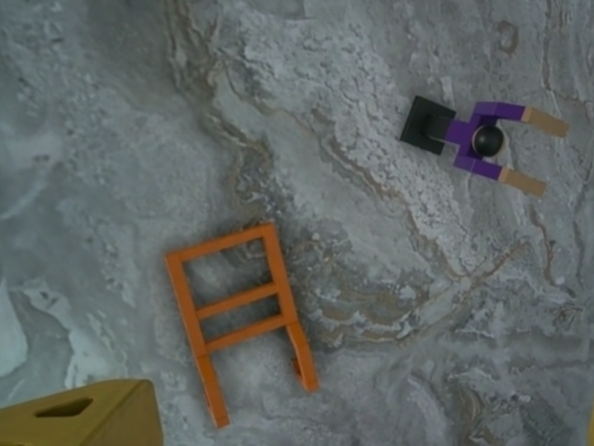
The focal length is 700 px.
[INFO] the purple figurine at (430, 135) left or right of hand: right
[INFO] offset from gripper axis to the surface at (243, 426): left 5 cm, down 15 cm
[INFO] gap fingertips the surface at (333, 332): 21 cm
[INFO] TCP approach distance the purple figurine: 19 cm
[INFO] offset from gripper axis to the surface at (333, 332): left 1 cm, down 12 cm
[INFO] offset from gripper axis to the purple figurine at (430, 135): right 2 cm, down 4 cm
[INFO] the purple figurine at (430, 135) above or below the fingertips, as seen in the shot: above
